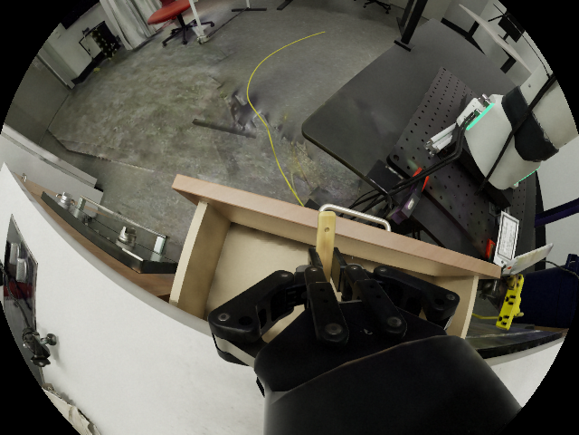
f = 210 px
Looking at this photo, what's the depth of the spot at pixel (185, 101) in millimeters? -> 1286
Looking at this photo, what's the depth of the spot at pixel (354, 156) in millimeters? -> 303
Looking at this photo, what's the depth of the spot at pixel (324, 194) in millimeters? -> 1097
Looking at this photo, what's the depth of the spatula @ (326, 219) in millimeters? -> 147
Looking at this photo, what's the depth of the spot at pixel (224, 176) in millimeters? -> 1126
